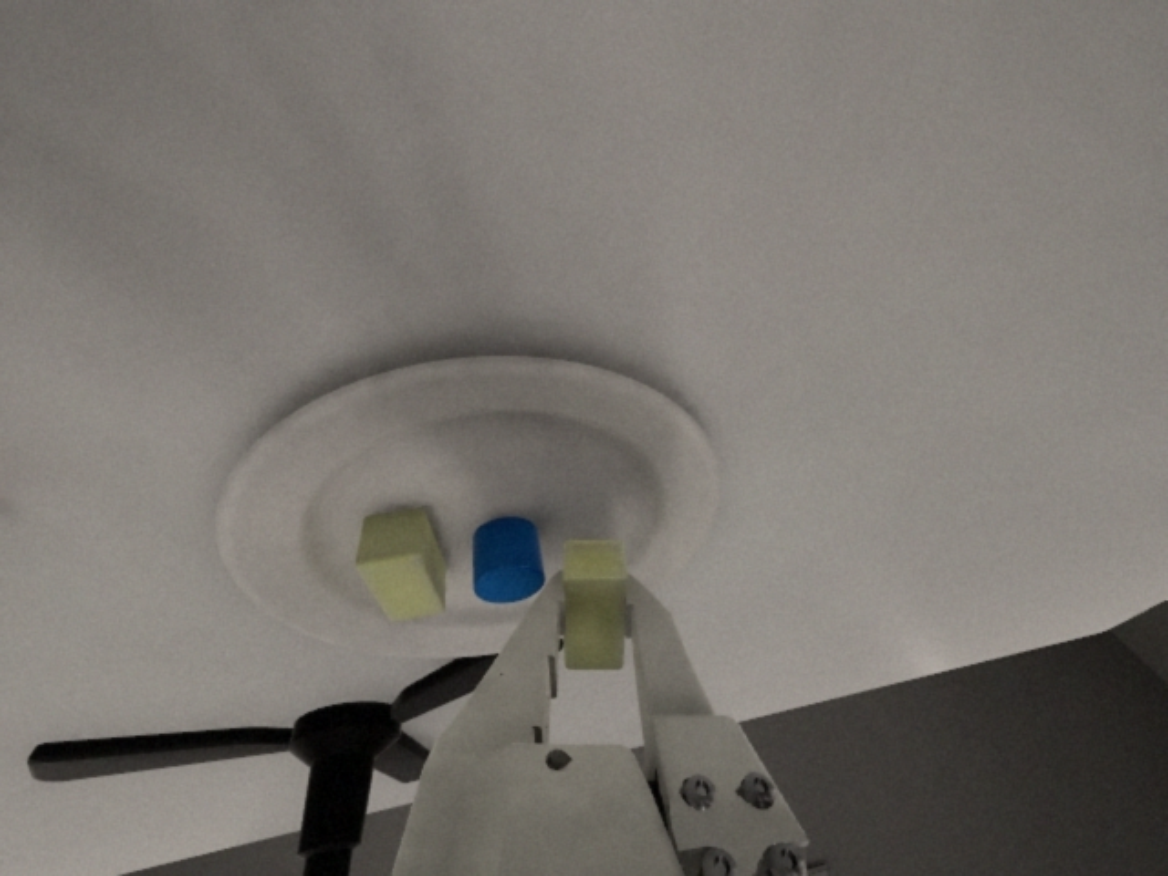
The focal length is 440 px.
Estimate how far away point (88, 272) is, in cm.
8.9
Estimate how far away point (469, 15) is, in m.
0.075
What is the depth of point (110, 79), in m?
0.072
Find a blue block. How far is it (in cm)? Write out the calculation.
Location: (510, 559)
Endpoints: (509, 516), (509, 601)
Size in the image = 601 - 516 = 85 px
Real size ~ 3.2 cm
Distance from the camera = focal length * real size / size in the image = 440 * 3.2 / 85 = 16.6 cm
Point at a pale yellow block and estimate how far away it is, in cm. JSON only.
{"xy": [604, 570], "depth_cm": 13.6}
